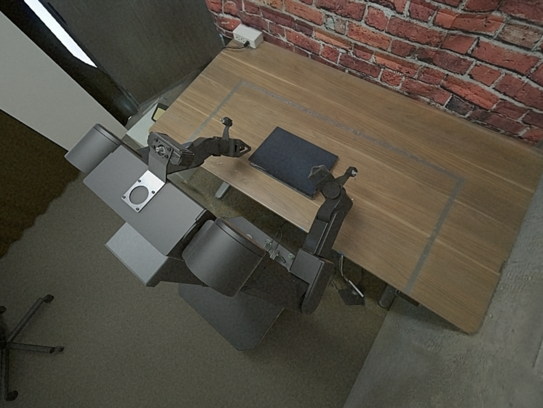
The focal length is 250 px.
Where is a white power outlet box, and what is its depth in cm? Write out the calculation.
Pixel: (253, 42)
Edge pixels: (234, 30), (261, 41)
Span in the image = √((261 − 234)² + (41 − 30)²) = 29 px
True span ≈ 14.9 cm
Depth = focal length × true span ÷ span in the image = 250 × 14.9 ÷ 29 = 128.4 cm
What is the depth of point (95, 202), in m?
2.092
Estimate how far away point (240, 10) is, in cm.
124.0
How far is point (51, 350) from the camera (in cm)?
164.9
